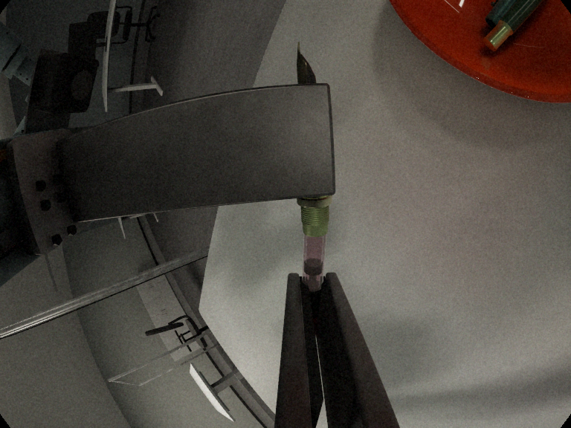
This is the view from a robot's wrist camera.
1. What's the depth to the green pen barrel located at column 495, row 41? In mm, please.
~70 millimeters
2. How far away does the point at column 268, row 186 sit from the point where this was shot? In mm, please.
~62 millimeters
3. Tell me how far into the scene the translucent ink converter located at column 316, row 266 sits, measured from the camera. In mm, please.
~79 millimeters
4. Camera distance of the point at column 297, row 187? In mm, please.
~62 millimeters
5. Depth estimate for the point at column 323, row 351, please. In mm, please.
~71 millimeters
